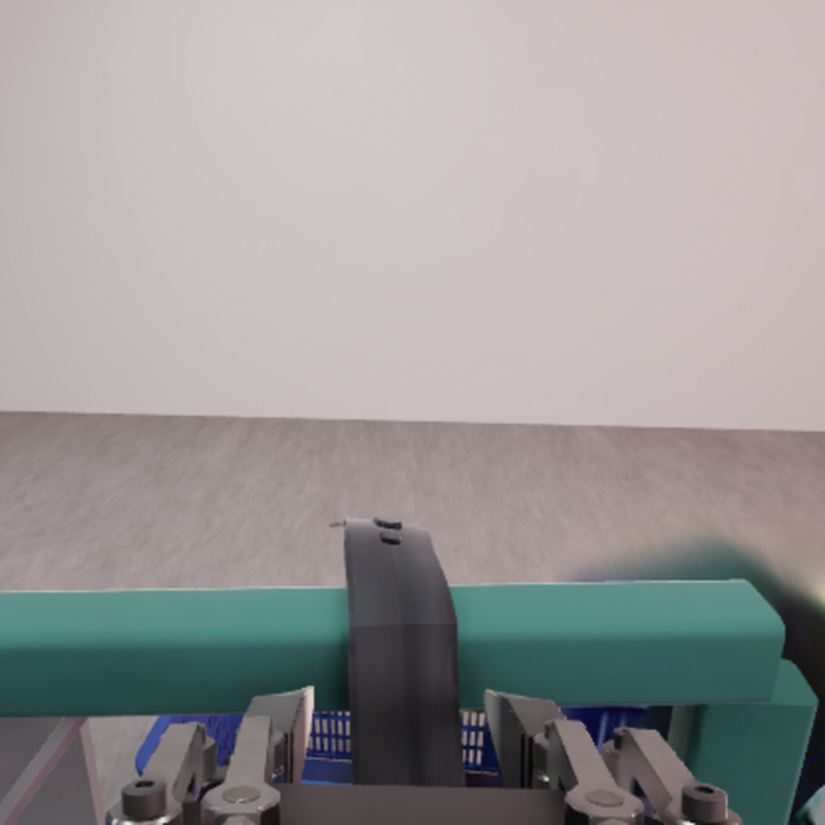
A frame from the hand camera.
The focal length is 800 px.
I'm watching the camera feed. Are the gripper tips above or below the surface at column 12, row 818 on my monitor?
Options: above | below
above
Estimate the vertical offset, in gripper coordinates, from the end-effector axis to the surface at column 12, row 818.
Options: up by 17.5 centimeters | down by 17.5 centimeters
down by 17.5 centimeters
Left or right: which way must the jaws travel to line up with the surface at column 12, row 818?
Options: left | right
left
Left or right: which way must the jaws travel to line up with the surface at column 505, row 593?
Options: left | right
right
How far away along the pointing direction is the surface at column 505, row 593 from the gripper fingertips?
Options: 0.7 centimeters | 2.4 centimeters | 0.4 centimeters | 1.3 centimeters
2.4 centimeters
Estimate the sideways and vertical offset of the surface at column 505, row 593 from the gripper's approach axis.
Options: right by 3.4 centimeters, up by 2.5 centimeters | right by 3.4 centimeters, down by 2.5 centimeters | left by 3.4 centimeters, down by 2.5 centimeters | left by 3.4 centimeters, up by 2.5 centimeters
right by 3.4 centimeters, up by 2.5 centimeters
